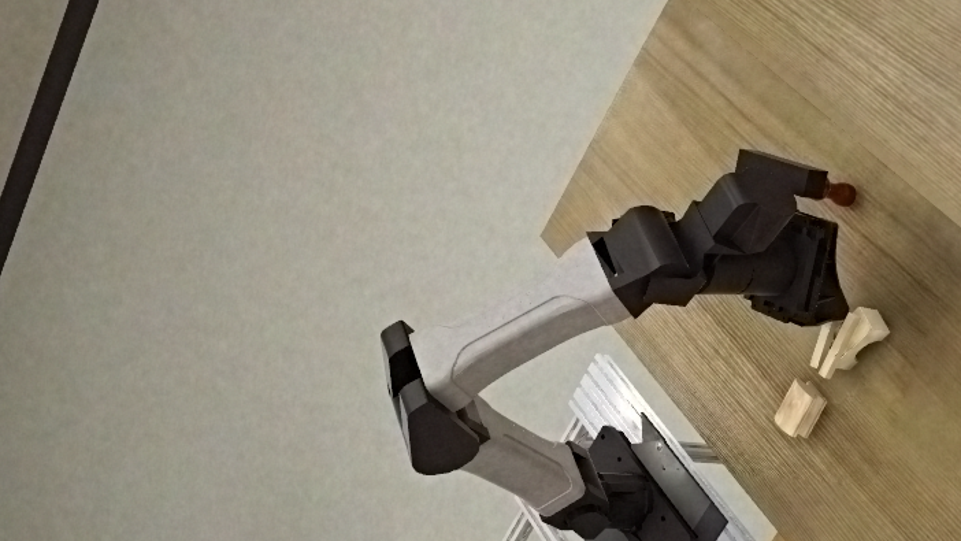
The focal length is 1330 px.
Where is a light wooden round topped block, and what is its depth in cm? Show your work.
Location: (809, 400)
Endpoints: (787, 433), (814, 384)
Size in pixels = √((814 - 787)² + (433 - 384)²) = 56 px
Physical size ≈ 5.8 cm
Distance = focal length · physical size / size in pixels = 1330 · 5.8 / 56 = 137.8 cm
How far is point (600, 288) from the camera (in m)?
1.11
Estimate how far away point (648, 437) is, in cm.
153.2
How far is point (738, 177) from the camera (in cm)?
112.0
